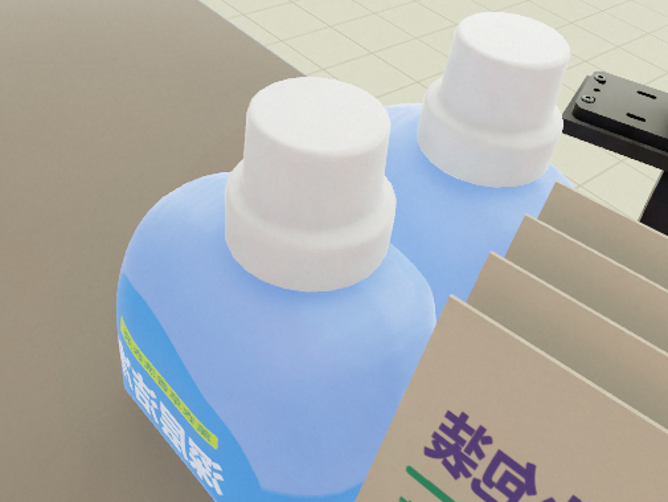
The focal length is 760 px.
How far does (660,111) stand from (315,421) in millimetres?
447

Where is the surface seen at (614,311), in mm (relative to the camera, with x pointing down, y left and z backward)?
(15, -70, -187)

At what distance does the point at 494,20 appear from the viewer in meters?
0.266

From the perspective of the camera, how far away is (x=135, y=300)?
0.876 feet

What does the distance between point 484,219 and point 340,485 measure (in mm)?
105

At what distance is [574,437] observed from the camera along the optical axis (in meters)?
0.160

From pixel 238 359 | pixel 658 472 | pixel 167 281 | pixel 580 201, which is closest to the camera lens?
pixel 658 472

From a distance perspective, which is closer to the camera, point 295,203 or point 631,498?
point 631,498

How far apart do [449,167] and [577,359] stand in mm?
112

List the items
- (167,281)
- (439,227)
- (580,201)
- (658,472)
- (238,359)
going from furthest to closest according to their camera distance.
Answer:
1. (439,227)
2. (167,281)
3. (238,359)
4. (580,201)
5. (658,472)

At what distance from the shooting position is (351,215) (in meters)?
0.213

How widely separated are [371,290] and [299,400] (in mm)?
39

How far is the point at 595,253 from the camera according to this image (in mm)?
187

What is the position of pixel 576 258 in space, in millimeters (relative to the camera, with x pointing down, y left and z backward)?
(2, -61, -190)

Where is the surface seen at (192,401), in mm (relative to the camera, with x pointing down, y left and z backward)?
(50, 47, -253)

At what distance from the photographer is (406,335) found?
232 millimetres

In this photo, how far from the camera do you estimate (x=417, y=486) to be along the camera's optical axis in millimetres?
188

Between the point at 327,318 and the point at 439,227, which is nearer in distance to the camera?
the point at 327,318

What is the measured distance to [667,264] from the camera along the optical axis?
0.195 meters

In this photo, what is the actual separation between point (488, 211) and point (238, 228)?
9.7 centimetres

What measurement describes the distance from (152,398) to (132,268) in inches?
2.01

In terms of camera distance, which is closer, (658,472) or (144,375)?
(658,472)

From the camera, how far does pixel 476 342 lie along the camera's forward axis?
0.556 feet
